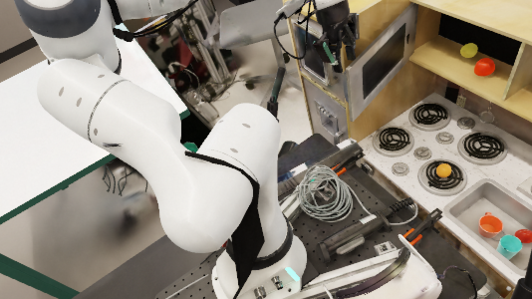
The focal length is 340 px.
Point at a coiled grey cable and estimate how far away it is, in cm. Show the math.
Location: (311, 174)
Edge pixels: (306, 213), (340, 180)
Apparent span = √((340 − 306)² + (213 − 180)²) = 47 px
Real span ≈ 12.6 cm
Depth = focal length × real span / apparent span = 340 × 12.6 / 47 = 91.1 cm
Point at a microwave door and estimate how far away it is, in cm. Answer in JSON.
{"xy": [364, 77], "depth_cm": 86.8}
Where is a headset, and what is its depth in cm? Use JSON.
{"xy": [408, 296], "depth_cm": 57.3}
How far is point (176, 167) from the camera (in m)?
0.453
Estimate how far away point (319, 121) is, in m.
1.316
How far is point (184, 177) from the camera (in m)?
0.449
